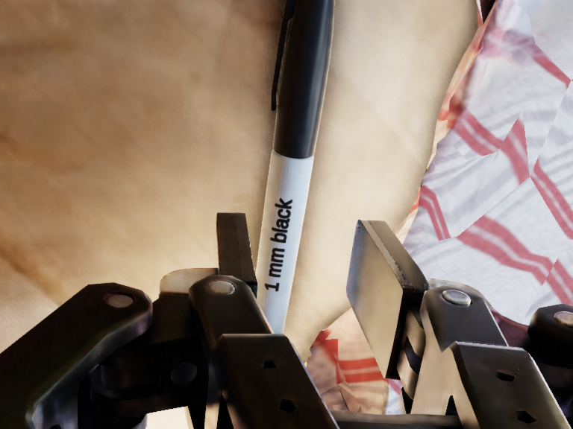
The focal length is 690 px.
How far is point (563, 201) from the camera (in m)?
0.196
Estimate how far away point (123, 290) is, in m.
0.121
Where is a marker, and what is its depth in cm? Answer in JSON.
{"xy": [273, 283], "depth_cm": 20.5}
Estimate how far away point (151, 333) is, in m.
0.120
